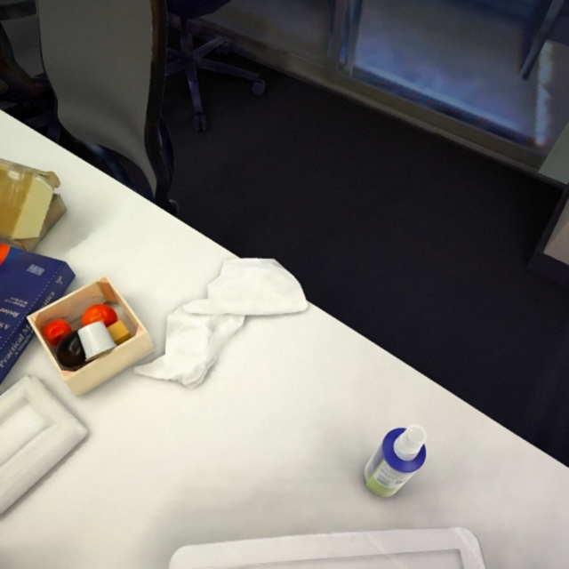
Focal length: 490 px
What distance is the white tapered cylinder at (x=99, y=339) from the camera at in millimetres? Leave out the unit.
704
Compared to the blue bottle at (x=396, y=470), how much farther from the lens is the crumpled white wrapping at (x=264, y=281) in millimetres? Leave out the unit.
280
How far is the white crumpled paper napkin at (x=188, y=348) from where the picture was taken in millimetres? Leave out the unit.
754
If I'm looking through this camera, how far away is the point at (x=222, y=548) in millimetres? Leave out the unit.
517
